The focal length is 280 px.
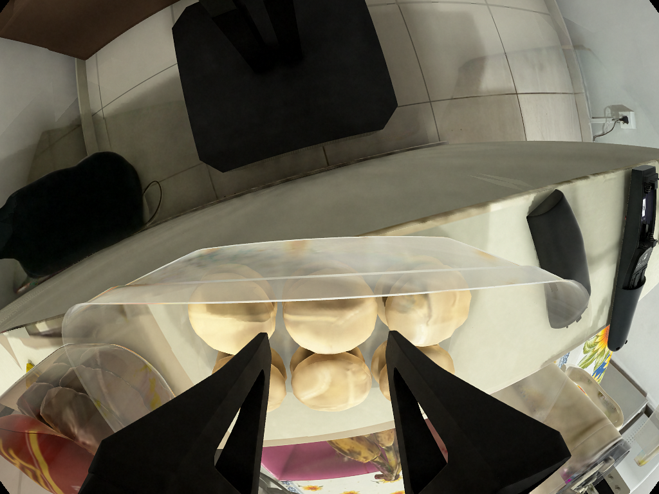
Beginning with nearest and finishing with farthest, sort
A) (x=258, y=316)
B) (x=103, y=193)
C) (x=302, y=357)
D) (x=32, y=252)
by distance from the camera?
(x=258, y=316) → (x=302, y=357) → (x=32, y=252) → (x=103, y=193)

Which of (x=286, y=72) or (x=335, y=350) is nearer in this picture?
(x=335, y=350)

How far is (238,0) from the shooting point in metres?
0.344

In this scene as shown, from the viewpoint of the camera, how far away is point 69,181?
0.567 meters

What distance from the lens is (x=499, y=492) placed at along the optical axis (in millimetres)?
28

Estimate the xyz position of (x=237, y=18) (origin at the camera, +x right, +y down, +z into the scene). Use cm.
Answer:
(-16.7, -41.3, 36.4)

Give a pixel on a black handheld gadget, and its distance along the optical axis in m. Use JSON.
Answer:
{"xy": [641, 206], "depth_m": 0.114}

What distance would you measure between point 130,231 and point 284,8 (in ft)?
2.928

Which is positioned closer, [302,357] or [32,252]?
[302,357]

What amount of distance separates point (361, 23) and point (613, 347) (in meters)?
0.911

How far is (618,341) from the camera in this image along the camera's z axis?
154 millimetres

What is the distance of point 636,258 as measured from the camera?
0.128 meters

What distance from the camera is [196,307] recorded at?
0.377 ft

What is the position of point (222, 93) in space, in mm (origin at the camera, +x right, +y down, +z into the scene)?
(-312, -446, 684)

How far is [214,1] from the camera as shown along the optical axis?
0.956 feet

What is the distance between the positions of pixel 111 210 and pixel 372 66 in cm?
94.8

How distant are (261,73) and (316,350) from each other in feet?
2.606

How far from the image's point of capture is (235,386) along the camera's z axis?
2.54 inches
